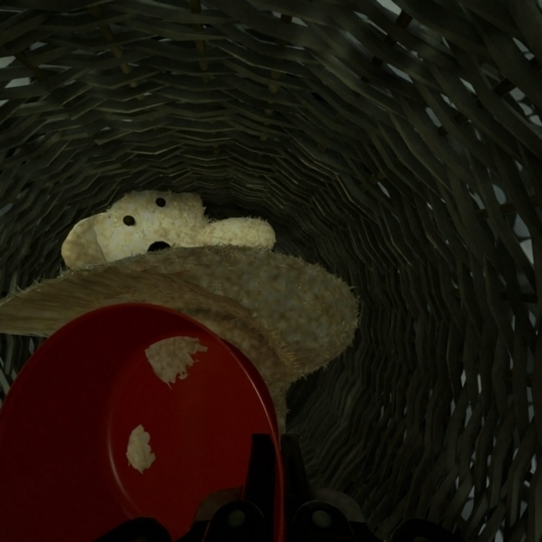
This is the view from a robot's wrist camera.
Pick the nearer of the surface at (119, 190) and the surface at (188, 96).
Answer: the surface at (188, 96)
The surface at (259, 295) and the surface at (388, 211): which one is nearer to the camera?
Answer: the surface at (259, 295)
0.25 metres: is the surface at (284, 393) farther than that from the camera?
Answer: no
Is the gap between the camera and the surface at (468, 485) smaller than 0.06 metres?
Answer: no
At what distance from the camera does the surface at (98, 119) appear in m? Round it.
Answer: roughly 0.11 metres
